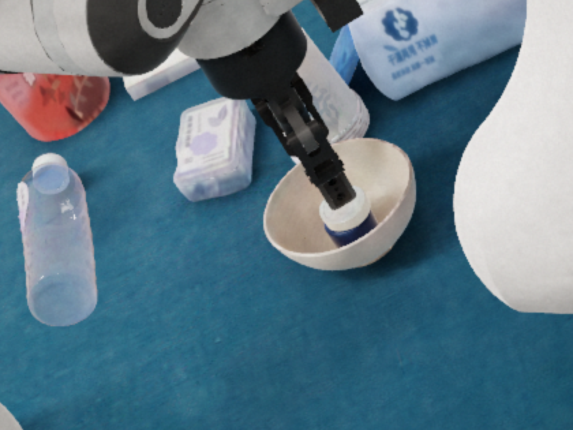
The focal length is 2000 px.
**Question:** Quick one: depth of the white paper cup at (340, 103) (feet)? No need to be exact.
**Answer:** 5

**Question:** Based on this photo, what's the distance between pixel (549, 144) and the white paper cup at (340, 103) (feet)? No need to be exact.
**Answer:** 2

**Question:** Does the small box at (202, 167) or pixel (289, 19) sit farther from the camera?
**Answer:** small box at (202, 167)

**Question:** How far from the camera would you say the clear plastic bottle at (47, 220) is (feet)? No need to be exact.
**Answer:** 5

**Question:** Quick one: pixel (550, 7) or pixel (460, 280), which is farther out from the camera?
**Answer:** pixel (460, 280)

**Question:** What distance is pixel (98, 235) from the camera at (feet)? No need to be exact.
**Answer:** 6

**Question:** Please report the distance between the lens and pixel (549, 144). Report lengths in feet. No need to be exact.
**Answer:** 3

